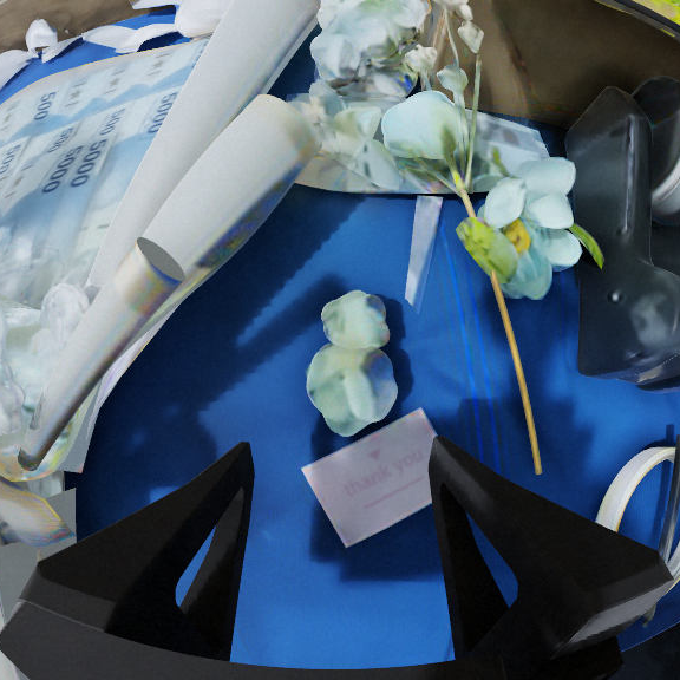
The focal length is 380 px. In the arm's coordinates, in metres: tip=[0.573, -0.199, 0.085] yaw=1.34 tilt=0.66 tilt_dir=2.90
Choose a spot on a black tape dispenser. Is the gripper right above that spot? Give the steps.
Black tape dispenser: at (654, 145)
Spot straight below the gripper: (339, 448)
Error right in the image ≈ 0.159 m
Error up in the image ≈ 0.132 m
Image right, in the arm's axes = (cos(yaw), sin(yaw)) = (cos(1.34), sin(1.34)) = (0.229, 0.973)
Image up, in the arm's axes = (-sin(yaw), cos(yaw)) = (-0.973, 0.229)
Move = error right × image right + error up × image up = 0.159 × (0.229, 0.973) + 0.132 × (-0.973, 0.229) = (-0.092, 0.185) m
New position = tip + move = (0.573, -0.199) + (-0.092, 0.185) = (0.481, -0.014) m
Distance to move = √((-0.092)² + 0.185²) = 0.207 m
Lined up (within 0.02 m)? 0.207 ≥ 0.02, so no
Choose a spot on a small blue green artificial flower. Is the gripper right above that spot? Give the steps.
Small blue green artificial flower: at (344, 397)
Spot straight below the gripper: (339, 448)
Error right in the image ≈ 0.001 m
Error up in the image ≈ 0.020 m
Image right, in the arm's axes = (cos(yaw), sin(yaw)) = (cos(1.34), sin(1.34)) = (0.229, 0.973)
Image up, in the arm's axes = (-sin(yaw), cos(yaw)) = (-0.973, 0.229)
Move = error right × image right + error up × image up = 0.001 × (0.229, 0.973) + 0.020 × (-0.973, 0.229) = (-0.019, 0.006) m
New position = tip + move = (0.573, -0.199) + (-0.019, 0.006) = (0.554, -0.193) m
Distance to move = √((-0.019)² + 0.006²) = 0.01992 m
Lined up (within 0.02 m)? 0.01992 < 0.02, so yes
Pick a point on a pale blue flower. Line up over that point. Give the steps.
Pale blue flower: at (510, 215)
Spot straight below the gripper: (339, 448)
Error right in the image ≈ 0.072 m
Error up in the image ≈ 0.092 m
Image right, in the arm's axes = (cos(yaw), sin(yaw)) = (cos(1.34), sin(1.34)) = (0.229, 0.973)
Image up, in the arm's axes = (-sin(yaw), cos(yaw)) = (-0.973, 0.229)
Move = error right × image right + error up × image up = 0.072 × (0.229, 0.973) + 0.092 × (-0.973, 0.229) = (-0.073, 0.091) m
New position = tip + move = (0.573, -0.199) + (-0.073, 0.091) = (0.500, -0.108) m
Distance to move = √((-0.073)² + 0.091²) = 0.117 m
Lined up before the move (within 0.02 m)? 0.117 ≥ 0.02, so no
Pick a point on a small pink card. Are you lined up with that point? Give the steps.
Small pink card: at (376, 499)
Spot straight below the gripper: (339, 448)
Error right in the image ≈ 0.015 m
Error up in the image ≈ -0.022 m
Image right, in the arm's axes = (cos(yaw), sin(yaw)) = (cos(1.34), sin(1.34)) = (0.229, 0.973)
Image up, in the arm's axes = (-sin(yaw), cos(yaw)) = (-0.973, 0.229)
Move = error right × image right + error up × image up = 0.015 × (0.229, 0.973) + (-0.022) × (-0.973, 0.229) = (0.025, 0.010) m
New position = tip + move = (0.573, -0.199) + (0.025, 0.010) = (0.598, -0.189) m
Distance to move = √(0.025² + 0.010²) = 0.027 m
Lined up (within 0.02 m)? 0.027 ≥ 0.02, so no
